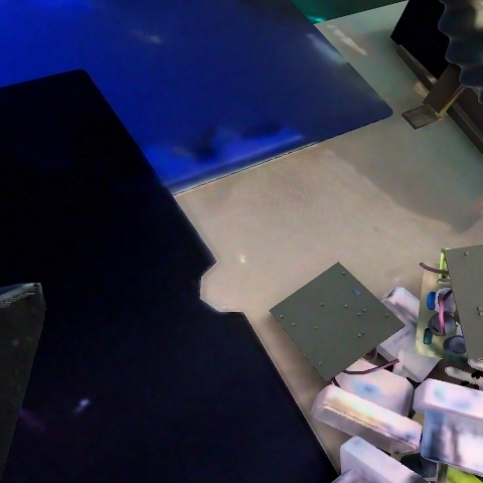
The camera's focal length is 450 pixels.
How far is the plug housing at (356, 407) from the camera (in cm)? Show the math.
True size ≈ 4.6 cm
Edge pixels: (313, 416), (411, 396)
Apparent size = sqrt((411 - 313)^2 + (416 - 396)^2) = 100 px
Depth = focal length * true size / apparent size = 450 * 4.6 / 100 = 20.7 cm
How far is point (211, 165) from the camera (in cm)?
28.7
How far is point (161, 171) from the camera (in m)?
0.280
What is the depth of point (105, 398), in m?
0.209
